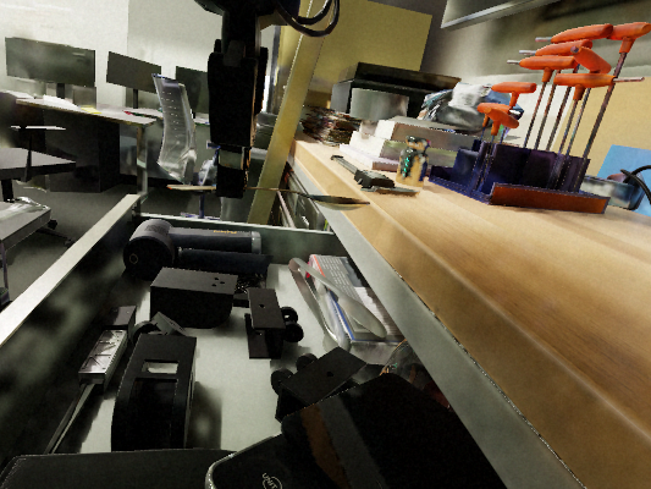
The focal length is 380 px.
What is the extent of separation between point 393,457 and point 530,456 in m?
0.09

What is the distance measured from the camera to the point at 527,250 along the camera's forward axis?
317 mm

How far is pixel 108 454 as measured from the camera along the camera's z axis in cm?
20.7

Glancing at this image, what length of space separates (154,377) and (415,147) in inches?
16.19

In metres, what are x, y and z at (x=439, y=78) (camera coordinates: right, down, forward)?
(0.246, -0.363, 0.844)

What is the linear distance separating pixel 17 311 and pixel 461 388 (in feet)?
0.94

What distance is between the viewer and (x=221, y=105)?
8.81 inches

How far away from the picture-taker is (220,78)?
0.689ft

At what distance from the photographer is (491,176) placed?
509mm

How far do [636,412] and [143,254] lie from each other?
17.48 inches

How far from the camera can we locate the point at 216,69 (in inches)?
8.10

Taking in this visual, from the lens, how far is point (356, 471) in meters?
0.21

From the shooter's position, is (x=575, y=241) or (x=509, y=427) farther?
(x=575, y=241)

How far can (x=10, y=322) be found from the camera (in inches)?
9.01

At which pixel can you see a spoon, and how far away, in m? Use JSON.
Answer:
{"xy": [349, 202], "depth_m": 0.323}

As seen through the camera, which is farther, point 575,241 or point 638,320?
point 575,241

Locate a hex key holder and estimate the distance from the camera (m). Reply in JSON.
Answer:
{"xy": [546, 191], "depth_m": 0.503}

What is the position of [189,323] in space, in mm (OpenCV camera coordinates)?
(-139, 80, 378)
